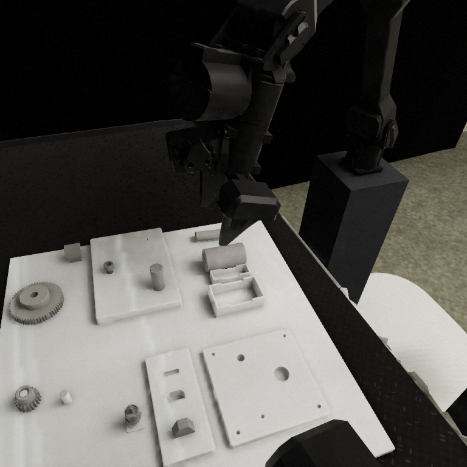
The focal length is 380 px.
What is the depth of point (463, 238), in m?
1.91
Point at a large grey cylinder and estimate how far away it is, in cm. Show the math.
Location: (222, 258)
Endpoints: (203, 260), (246, 253)
Apparent size = √((246 − 203)² + (260 − 253)²) = 44 px
Actual size ≈ 6.2 cm
Depth = focal length × actual size ÷ apparent size = 380 × 6.2 ÷ 44 = 53.5 cm
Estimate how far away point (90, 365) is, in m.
0.43
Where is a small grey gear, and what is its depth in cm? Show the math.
Location: (34, 399)
Endpoints: (20, 387), (33, 409)
Apparent size = √((33 − 20)² + (409 − 387)²) = 26 px
Actual size ≈ 2.8 cm
Depth = focal length × actual size ÷ apparent size = 380 × 2.8 ÷ 26 = 40.9 cm
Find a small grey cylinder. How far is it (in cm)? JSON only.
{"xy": [210, 233], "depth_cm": 59.4}
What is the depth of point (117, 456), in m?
0.37
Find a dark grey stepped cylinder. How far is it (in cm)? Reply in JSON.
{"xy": [131, 418], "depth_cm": 36.9}
